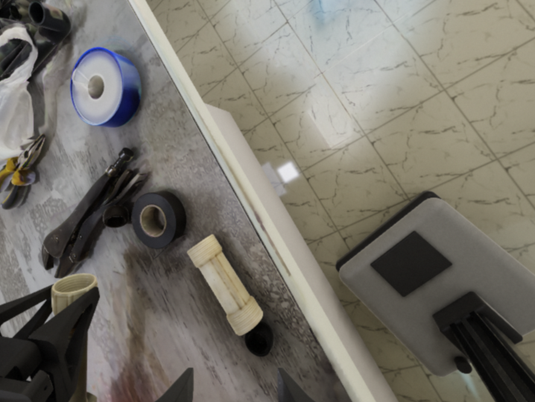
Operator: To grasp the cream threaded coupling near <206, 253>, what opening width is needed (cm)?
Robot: 2.6
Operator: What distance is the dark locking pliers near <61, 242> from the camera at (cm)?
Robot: 33.4
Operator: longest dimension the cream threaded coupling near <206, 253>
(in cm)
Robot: 8.6
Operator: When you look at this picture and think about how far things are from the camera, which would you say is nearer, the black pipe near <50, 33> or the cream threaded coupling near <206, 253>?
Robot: cream threaded coupling
